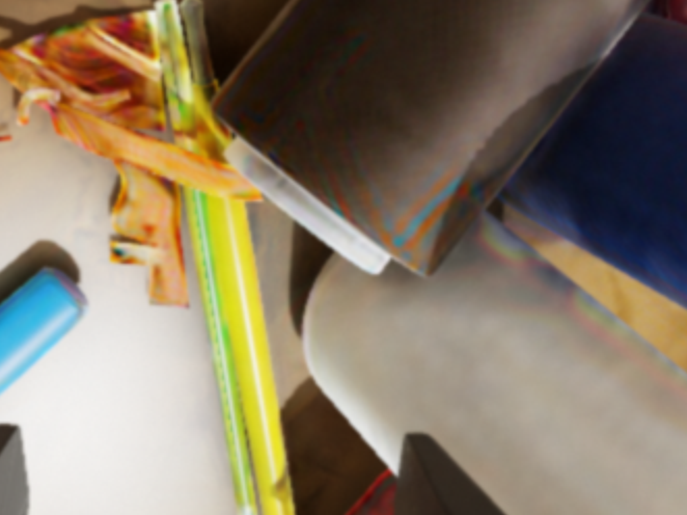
- In the wrist-mounted camera's picture, how far above or below the tool's aim does the orange snippets at (x=88, y=88) appear?
- up: 2.1 centimeters
- Along the approach axis, how far is the green yellow rod at (x=214, y=308) ahead of the jaws?
- approx. 7.7 centimeters
- fingers to the yellow rod at (x=260, y=439) how far
- approx. 10.2 centimeters
- Given the gripper's current pointing direction, how far ahead of the fingertips is the flat orange snippet at (x=144, y=198)?
- approx. 7.7 centimeters
- If the gripper were to line up with the surface at (x=337, y=420), would it shift left or right?
- right
- By how much should the gripper move forward to bring its tips level with the orange snippets at (x=88, y=88)?
- approx. 7.6 centimeters
